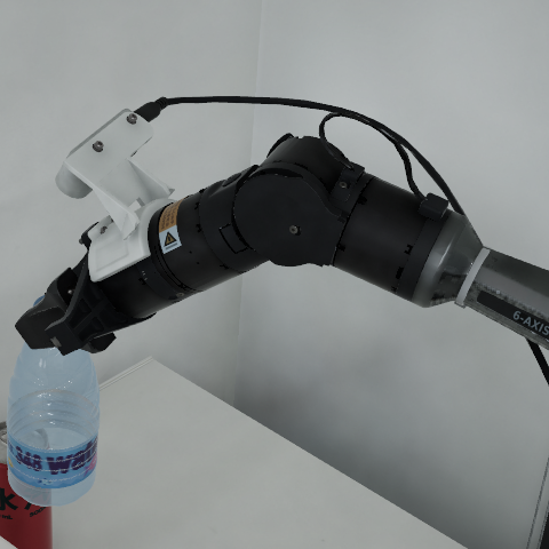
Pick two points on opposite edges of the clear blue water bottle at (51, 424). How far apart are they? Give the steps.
Real span ≈ 6.5 cm
Edge pixels: (5, 421), (98, 428)
Span in pixels = √((98 - 5)² + (428 - 421)²) = 93 px
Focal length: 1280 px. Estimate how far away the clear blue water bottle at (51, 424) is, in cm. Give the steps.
Depth = focal length · real span / span in pixels = 1280 · 6.5 / 93 = 89.5 cm
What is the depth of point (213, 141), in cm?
134.8
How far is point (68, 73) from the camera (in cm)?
114.7
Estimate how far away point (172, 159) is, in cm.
130.8
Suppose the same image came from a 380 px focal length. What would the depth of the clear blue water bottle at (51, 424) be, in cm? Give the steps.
Depth = focal length · real span / span in pixels = 380 · 6.5 / 93 = 26.6 cm
